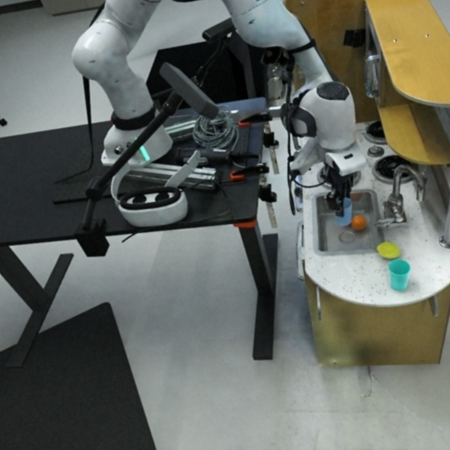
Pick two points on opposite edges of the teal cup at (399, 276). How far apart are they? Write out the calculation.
True size ≈ 7.5 cm
Edges: (399, 259), (399, 290)
Apparent size = 290 − 259 = 31 px
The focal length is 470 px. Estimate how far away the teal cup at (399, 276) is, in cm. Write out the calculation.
Depth = focal length × true size / apparent size = 470 × 7.5 / 31 = 113.7 cm
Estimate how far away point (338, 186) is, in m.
1.149
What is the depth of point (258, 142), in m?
1.432
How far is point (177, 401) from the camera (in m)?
1.645
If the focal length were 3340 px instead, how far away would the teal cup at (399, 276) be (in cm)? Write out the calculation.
Depth = focal length × true size / apparent size = 3340 × 7.5 / 31 = 808.1 cm
